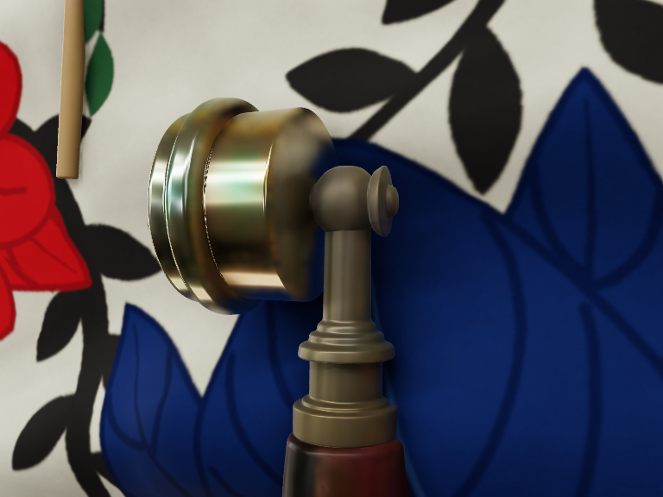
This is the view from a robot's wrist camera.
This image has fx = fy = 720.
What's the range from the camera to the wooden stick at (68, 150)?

Estimated at 254 millimeters.

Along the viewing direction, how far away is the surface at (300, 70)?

It's roughly 220 millimeters from the lens.

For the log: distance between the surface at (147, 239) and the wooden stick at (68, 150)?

Roughly 44 millimeters in a straight line.

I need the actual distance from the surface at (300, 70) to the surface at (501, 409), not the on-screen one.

About 116 millimeters.

